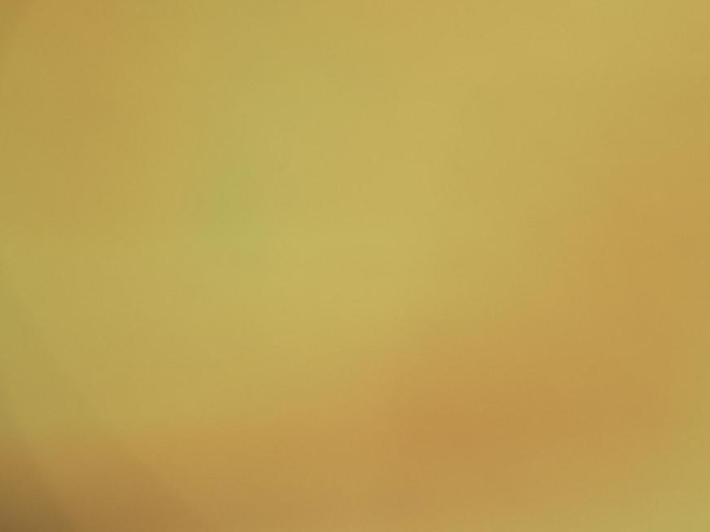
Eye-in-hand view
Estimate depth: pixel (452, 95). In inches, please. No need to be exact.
3 in

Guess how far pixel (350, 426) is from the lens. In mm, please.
60 mm

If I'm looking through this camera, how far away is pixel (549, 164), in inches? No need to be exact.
3 in

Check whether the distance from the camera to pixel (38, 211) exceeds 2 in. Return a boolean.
true

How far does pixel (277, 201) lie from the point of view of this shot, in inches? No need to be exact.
3 in

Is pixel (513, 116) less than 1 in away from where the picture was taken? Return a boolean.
false

